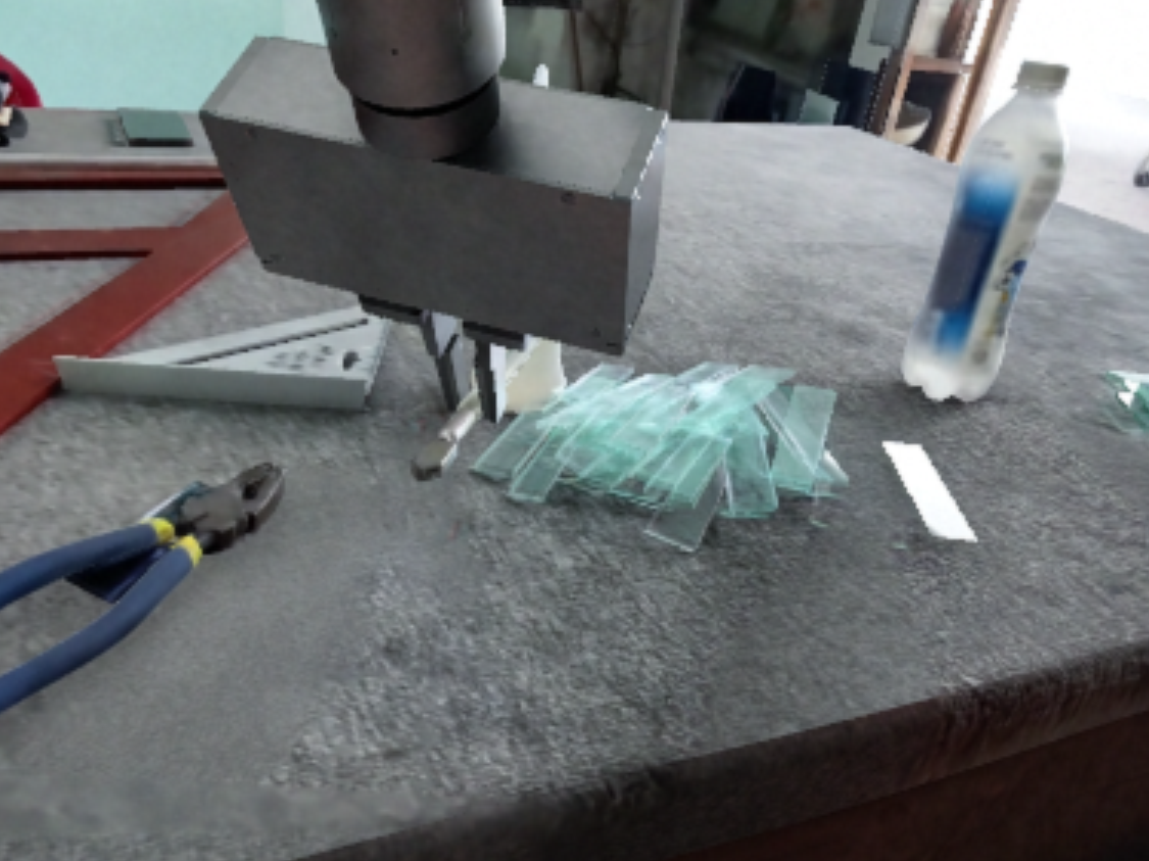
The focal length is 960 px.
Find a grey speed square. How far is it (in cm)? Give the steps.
Location: (286, 375)
Endpoints: (52, 356), (379, 356)
Size in pixels = 379 - 52 = 327 px
Actual size ~ 18.9 cm
Distance = focal length * actual size / size in pixels = 960 * 18.9 / 327 = 55.5 cm
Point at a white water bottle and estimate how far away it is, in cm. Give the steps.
Location: (975, 323)
Endpoints: (937, 397), (1040, 89)
Size in pixels = sqrt((1040 - 937)**2 + (397 - 89)**2) = 325 px
Actual size ~ 19.6 cm
Distance = focal length * actual size / size in pixels = 960 * 19.6 / 325 = 57.9 cm
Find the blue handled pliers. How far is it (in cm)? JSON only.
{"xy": [237, 497], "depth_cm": 45.0}
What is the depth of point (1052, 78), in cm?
56.3
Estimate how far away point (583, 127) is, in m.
0.296
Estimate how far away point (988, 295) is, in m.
0.617
